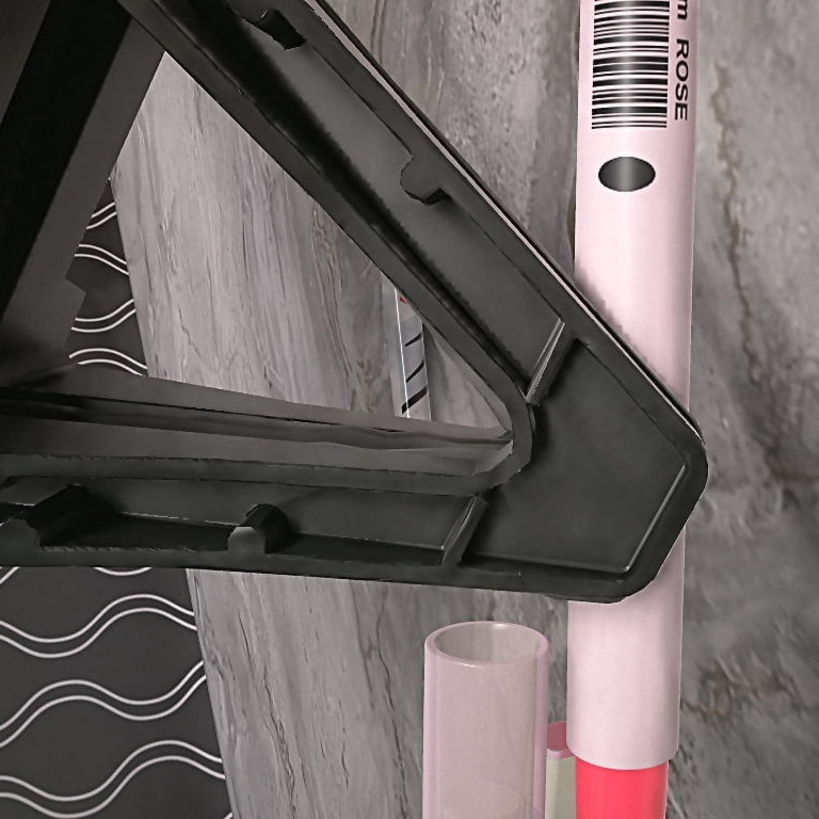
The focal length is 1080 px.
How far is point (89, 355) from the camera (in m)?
0.663
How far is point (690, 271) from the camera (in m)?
0.086
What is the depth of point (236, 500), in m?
0.085
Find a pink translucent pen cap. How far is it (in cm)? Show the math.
Location: (492, 779)
Endpoints: (423, 719), (546, 721)
Apparent size = √((546 - 423)² + (721 - 719)²) = 123 px
Actual size ≈ 1.0 cm
Depth = focal length · actual size / apparent size = 1080 · 1.0 / 123 = 8.8 cm
